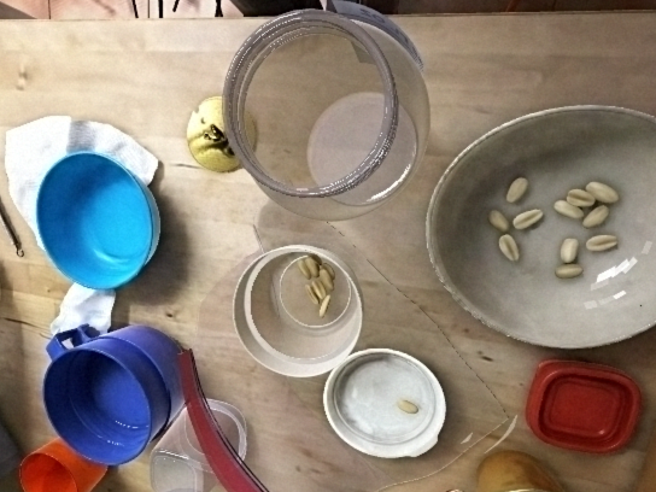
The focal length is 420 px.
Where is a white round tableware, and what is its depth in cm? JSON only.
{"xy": [373, 397], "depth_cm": 35.9}
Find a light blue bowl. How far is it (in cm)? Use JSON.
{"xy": [95, 240], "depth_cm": 40.3}
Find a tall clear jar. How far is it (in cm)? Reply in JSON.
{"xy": [293, 87], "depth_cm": 24.1}
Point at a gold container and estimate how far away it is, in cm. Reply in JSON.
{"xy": [517, 482], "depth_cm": 29.5}
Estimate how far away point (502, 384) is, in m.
0.332
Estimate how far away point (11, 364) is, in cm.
48.0
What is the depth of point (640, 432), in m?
0.312
